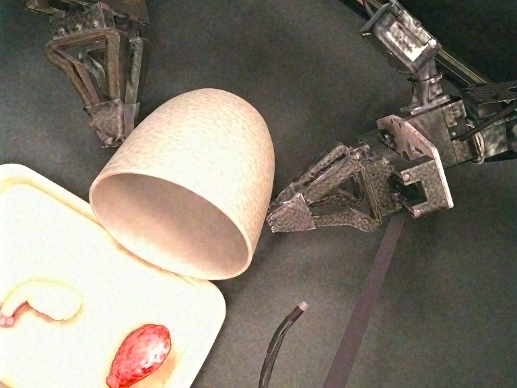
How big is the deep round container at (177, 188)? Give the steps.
True size ≈ 14.7 cm
Edges: (157, 265), (215, 88)
Size in the image = √((215 − 157)² + (265 − 88)²) = 186 px
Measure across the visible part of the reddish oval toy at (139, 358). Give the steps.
True size ≈ 3.2 cm
Edges: (120, 345), (156, 369)
Size in the image = √((156 − 120)² + (369 − 345)²) = 43 px
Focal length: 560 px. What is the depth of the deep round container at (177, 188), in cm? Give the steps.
Distance = focal length × true size / size in the image = 560 × 14.7 / 186 = 44.3 cm
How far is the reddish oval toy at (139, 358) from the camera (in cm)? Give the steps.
Distance = focal length × true size / size in the image = 560 × 3.2 / 43 = 41.7 cm
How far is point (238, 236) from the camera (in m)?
0.443
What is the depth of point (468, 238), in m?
0.531
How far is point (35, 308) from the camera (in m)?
0.416
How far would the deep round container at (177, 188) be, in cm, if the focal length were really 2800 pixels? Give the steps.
Distance = focal length × true size / size in the image = 2800 × 14.7 / 186 = 221.3 cm
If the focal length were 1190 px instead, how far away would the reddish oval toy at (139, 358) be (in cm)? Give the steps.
Distance = focal length × true size / size in the image = 1190 × 3.2 / 43 = 88.6 cm
